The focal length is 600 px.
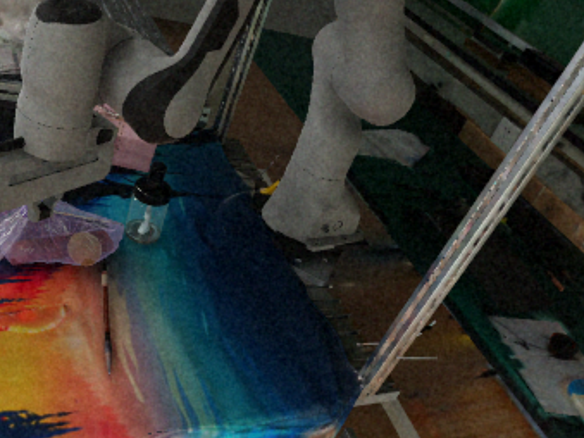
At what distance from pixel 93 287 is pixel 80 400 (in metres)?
0.22

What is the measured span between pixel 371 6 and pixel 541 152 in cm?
36.3

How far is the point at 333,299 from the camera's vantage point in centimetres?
113.0

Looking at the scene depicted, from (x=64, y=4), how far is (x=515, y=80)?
1311 mm

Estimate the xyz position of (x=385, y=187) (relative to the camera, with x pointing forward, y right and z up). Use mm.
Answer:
(1589, 242, 81)

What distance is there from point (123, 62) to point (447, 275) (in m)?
0.49

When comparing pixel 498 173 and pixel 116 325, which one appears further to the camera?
pixel 116 325

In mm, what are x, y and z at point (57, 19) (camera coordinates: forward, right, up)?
(641, -253, 214)

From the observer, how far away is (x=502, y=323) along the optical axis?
1.25 meters

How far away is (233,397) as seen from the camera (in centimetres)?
85.5

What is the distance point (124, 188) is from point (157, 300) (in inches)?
12.41

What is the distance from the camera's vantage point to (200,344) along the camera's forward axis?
36.07 inches

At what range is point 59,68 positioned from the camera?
65.3 cm

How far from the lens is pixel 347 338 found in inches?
41.39

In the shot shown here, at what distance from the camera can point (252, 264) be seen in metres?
1.11

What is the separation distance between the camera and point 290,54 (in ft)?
7.25

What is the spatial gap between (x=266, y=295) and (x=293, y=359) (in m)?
0.15

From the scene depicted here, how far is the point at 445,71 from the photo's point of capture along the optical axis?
2085 mm

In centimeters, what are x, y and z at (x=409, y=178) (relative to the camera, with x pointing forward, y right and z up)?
(168.8, 32.3, 11.0)
